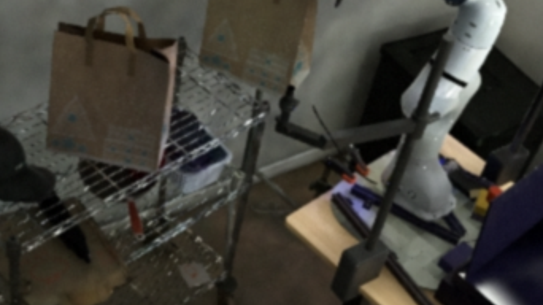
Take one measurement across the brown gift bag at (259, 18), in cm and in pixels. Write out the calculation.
Real size ≈ 32.2 cm
Endpoints: (206, 9), (313, 27)
Size in the image = √((313 - 206)² + (27 - 9)²) = 109 px
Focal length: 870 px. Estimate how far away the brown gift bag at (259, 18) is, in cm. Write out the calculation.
Distance from the camera = focal length · real size / size in the image = 870 · 32.2 / 109 = 257.0 cm
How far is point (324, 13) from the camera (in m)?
3.316
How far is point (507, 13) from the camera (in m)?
3.719
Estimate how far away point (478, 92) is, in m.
3.395
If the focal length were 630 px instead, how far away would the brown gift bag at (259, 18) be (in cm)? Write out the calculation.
Distance from the camera = focal length · real size / size in the image = 630 · 32.2 / 109 = 186.1 cm
